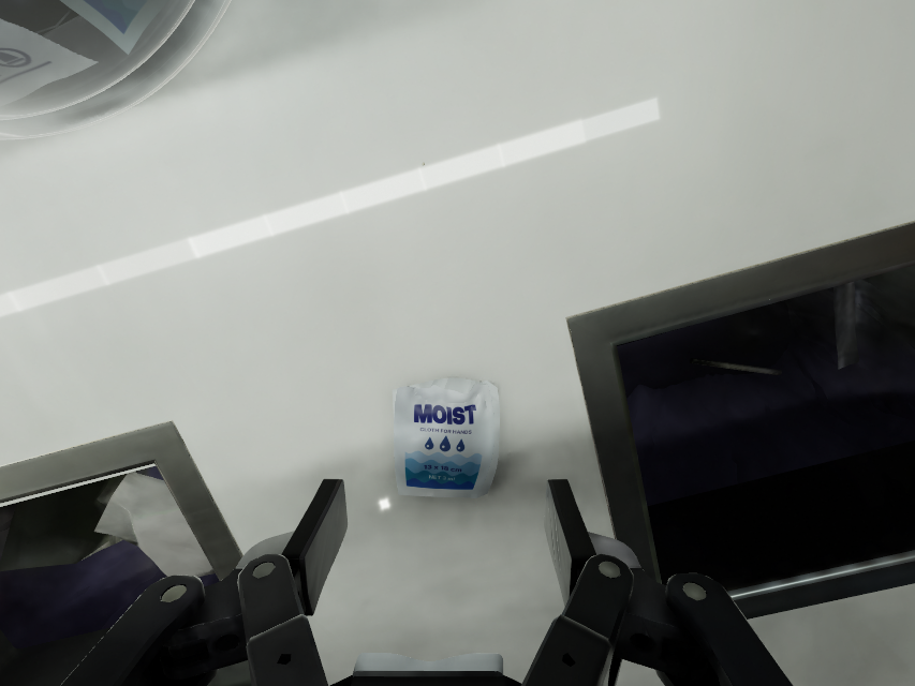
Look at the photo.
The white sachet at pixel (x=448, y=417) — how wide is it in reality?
Approximately 48mm
